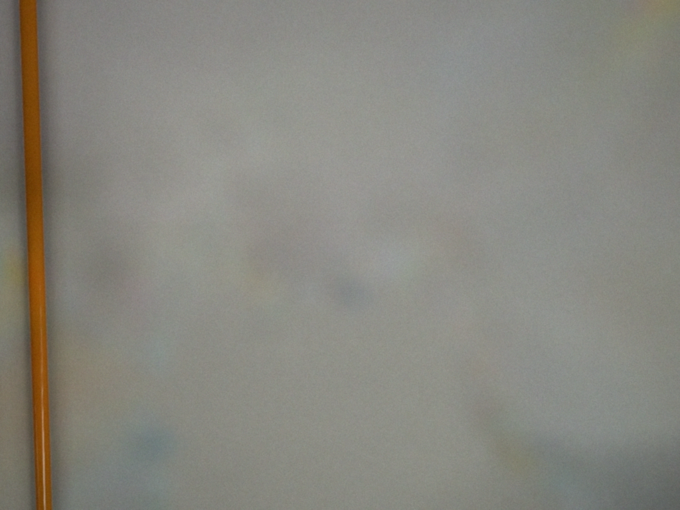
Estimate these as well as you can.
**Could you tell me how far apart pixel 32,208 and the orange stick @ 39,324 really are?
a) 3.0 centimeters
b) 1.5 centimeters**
a

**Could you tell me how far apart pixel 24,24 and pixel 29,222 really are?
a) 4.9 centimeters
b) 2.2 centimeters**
a

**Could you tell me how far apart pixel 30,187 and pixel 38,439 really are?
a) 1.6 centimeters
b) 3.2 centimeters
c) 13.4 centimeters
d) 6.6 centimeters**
d

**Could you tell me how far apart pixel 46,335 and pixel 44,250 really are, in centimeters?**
2.2 centimeters

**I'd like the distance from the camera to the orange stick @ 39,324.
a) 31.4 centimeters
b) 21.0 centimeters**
b

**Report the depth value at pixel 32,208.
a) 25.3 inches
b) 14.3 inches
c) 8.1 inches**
c

